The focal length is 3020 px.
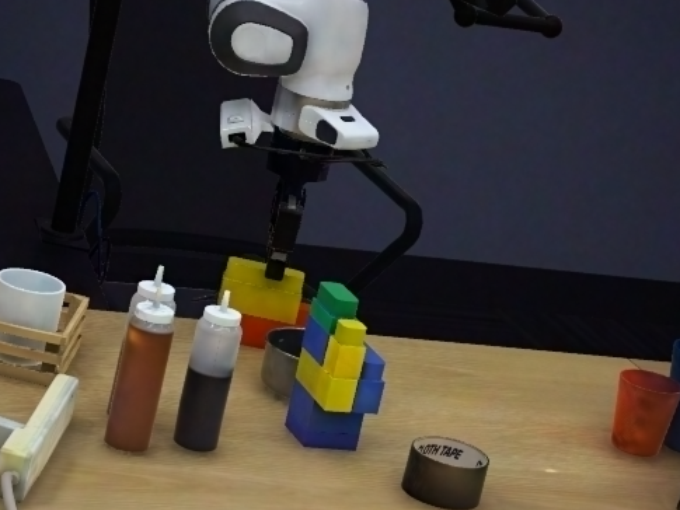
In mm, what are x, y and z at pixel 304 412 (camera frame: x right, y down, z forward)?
(-38, 172, 3296)

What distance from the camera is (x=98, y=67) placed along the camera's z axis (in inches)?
148.37

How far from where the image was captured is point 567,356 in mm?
3826

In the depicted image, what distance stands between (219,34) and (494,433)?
21.89 inches

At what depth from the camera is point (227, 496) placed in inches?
122.04

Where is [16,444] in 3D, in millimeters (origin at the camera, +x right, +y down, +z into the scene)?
(-318, 186, 2964)

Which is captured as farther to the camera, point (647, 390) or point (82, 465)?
point (647, 390)

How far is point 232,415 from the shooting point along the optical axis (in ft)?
10.955

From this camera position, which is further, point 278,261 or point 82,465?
point 278,261

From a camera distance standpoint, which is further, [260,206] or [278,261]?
[260,206]

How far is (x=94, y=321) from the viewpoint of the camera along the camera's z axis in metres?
3.546

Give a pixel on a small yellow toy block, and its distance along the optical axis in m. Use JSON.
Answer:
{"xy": [352, 353], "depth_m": 3.235}

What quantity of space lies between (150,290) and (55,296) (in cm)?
15.9

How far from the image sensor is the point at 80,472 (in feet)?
10.080

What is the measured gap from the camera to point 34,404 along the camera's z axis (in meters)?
3.235

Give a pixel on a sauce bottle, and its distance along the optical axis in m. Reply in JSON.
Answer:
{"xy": [140, 408], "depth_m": 3.140}

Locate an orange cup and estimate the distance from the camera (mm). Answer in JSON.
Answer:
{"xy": [648, 412], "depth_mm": 3484}

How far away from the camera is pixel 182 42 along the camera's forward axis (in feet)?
15.742

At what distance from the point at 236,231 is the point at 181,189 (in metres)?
0.118
